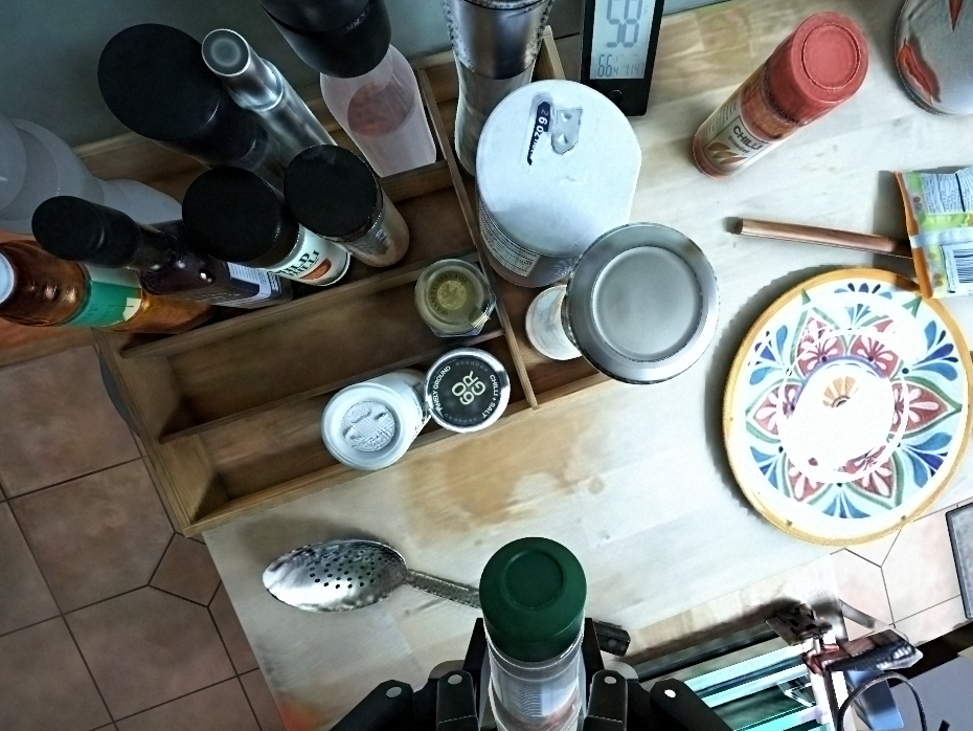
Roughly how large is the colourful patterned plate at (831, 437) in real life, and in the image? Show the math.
True size ≈ 26.6 cm
Edge pixels: (786, 532), (912, 280)
Apparent size = sqrt((912 - 786)^2 + (532 - 280)^2) = 282 px
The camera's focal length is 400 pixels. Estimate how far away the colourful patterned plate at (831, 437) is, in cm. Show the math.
Depth = focal length * true size / apparent size = 400 * 26.6 / 282 = 37.7 cm
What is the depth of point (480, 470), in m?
0.356
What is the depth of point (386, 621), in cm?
35.6
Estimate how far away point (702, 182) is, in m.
0.362
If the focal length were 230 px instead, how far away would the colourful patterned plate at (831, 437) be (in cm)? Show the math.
Depth = focal length * true size / apparent size = 230 * 26.6 / 282 = 21.7 cm
